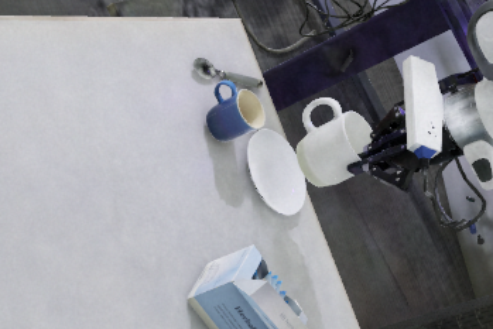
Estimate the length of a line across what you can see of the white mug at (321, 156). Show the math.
True span ≈ 11.2 cm
Edges: (309, 181), (343, 114)
Span in the image = √((343 - 309)² + (181 - 114)²) = 75 px
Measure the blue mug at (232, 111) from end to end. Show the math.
True span ≈ 8.4 cm
Edges: (220, 82), (243, 135)
Span in the image = √((243 - 220)² + (135 - 82)²) = 58 px
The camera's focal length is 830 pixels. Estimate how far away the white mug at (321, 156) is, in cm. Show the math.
Distance = focal length · true span / span in the image = 830 · 11.2 / 75 = 123.9 cm
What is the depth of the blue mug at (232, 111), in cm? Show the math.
Distance = focal length · true span / span in the image = 830 · 8.4 / 58 = 120.2 cm
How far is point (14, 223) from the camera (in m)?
0.878
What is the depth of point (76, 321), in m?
0.890
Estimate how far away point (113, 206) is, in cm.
100.1
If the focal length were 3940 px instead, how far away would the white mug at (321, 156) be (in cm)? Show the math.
Distance = focal length · true span / span in the image = 3940 · 11.2 / 75 = 588.4 cm
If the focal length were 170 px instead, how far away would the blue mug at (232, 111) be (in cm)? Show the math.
Distance = focal length · true span / span in the image = 170 · 8.4 / 58 = 24.6 cm
